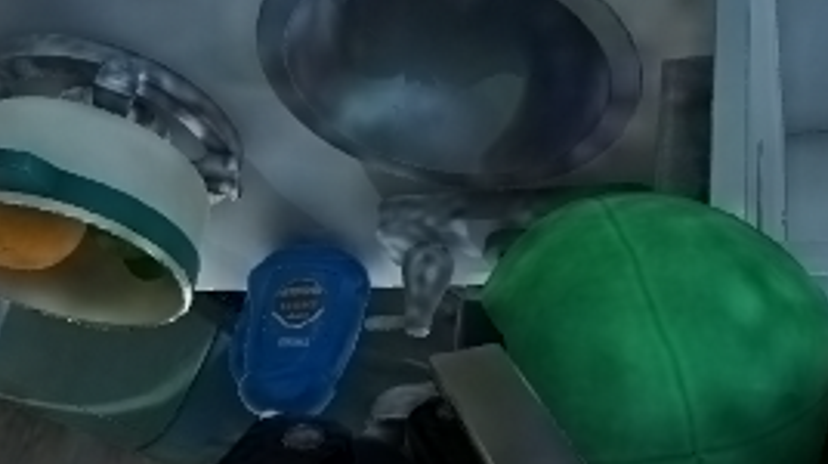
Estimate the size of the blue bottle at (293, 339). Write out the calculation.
Actual size ≈ 10.0 cm
Opposite edges: (274, 411), (320, 244)
Size in the image = √((320 - 274)² + (411 - 244)²) = 173 px
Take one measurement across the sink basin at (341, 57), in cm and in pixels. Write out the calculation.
Actual size ≈ 16.4 cm
Opposite edges: (259, 10), (636, 105)
Size in the image = √((636 - 259)² + (105 - 10)²) = 389 px
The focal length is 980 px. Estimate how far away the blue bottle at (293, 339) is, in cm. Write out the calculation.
Depth = focal length · actual size / size in the image = 980 · 10.0 / 173 = 56.6 cm
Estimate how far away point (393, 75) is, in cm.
49.0
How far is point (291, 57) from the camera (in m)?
0.437
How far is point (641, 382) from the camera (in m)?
0.136
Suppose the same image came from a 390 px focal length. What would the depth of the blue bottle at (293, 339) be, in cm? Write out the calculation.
Depth = focal length · actual size / size in the image = 390 · 10.0 / 173 = 22.5 cm
